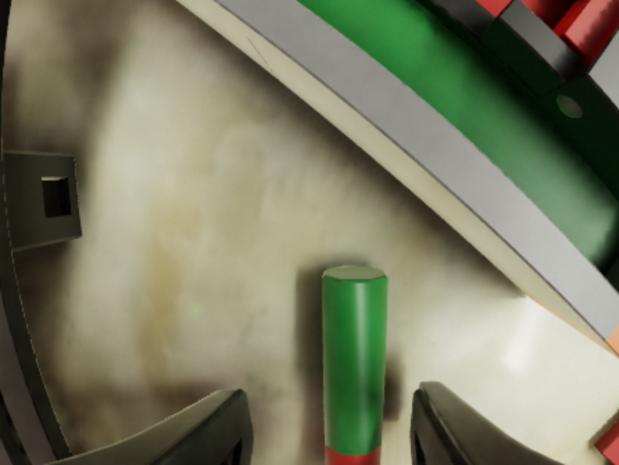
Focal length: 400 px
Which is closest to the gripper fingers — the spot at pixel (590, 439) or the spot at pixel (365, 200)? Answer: The spot at pixel (365, 200)
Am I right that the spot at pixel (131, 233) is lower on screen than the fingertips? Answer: No
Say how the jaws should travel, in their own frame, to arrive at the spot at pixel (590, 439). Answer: Right: 7.2 cm, down: 2.4 cm, forward: 0.7 cm
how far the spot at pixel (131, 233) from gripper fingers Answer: Around 5.8 cm
